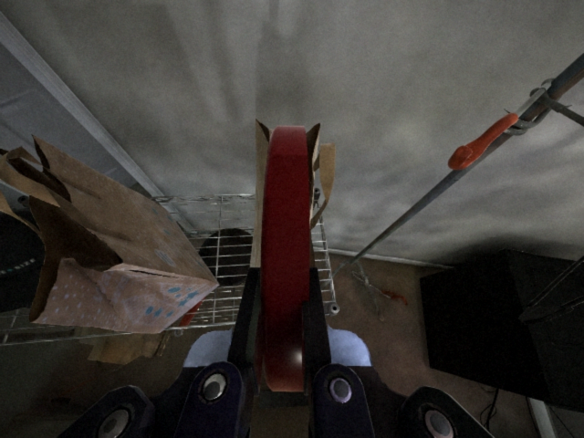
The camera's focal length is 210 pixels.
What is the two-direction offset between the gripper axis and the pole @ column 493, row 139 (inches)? You'd move 10.4 in to the right and 1.1 in up.
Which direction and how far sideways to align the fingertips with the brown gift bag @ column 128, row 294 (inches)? Around 11.3 in to the left.
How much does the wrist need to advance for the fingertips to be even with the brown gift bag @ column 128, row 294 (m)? 0.194 m more.
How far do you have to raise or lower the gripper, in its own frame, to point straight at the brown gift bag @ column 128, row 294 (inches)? You'd move 9.0 in down.
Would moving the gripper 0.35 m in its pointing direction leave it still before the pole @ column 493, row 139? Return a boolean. false
